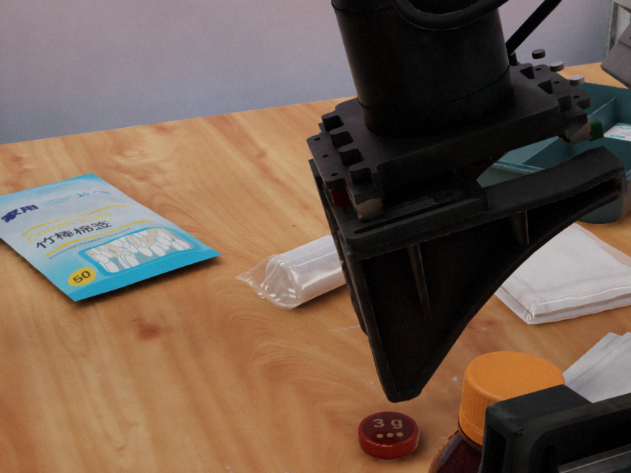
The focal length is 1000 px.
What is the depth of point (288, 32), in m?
0.930
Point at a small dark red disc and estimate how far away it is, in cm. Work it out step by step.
Location: (390, 444)
Opposite edges: (357, 435), (418, 435)
Apparent size = 418 - 357 = 61 px
True size ≈ 2.6 cm
Depth = focal length · true size / apparent size = 1000 · 2.6 / 61 = 42.6 cm
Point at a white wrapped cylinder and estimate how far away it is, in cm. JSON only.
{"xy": [302, 270], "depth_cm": 53.3}
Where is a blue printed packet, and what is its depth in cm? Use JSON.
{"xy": [93, 253], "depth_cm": 58.3}
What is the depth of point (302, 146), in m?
0.784
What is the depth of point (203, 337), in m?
0.514
